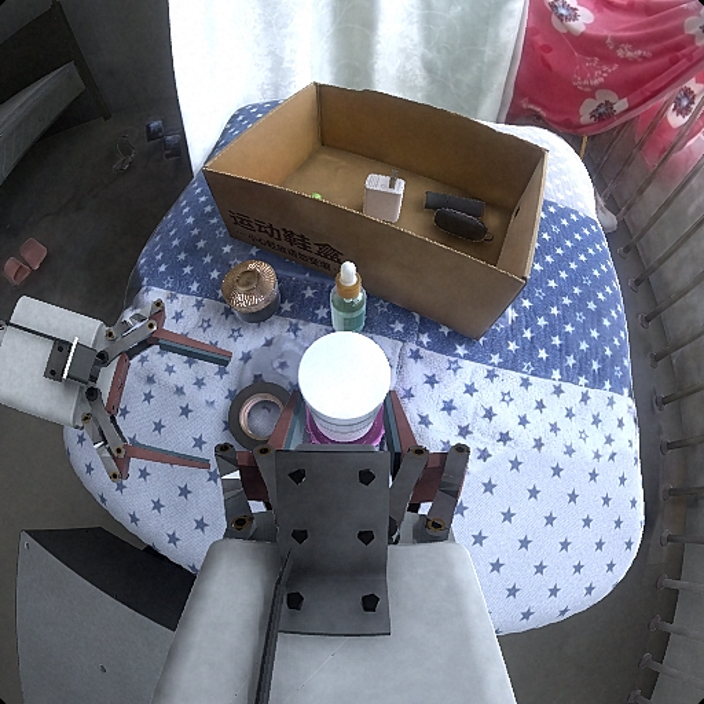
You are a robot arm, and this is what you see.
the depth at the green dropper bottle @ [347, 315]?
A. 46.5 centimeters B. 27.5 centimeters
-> B. 27.5 centimeters
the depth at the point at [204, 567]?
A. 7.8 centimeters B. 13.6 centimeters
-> A. 7.8 centimeters
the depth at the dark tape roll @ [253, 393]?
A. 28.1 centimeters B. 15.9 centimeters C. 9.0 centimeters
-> A. 28.1 centimeters
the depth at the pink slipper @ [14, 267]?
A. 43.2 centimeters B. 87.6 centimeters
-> B. 87.6 centimeters
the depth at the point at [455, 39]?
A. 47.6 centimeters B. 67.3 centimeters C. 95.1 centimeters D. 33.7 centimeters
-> B. 67.3 centimeters
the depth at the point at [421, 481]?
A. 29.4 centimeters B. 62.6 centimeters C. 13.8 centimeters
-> C. 13.8 centimeters
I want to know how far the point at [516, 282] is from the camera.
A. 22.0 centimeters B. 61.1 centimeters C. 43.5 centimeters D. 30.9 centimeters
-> A. 22.0 centimeters
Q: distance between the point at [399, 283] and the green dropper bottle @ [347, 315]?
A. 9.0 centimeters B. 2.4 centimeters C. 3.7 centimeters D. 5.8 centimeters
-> D. 5.8 centimeters
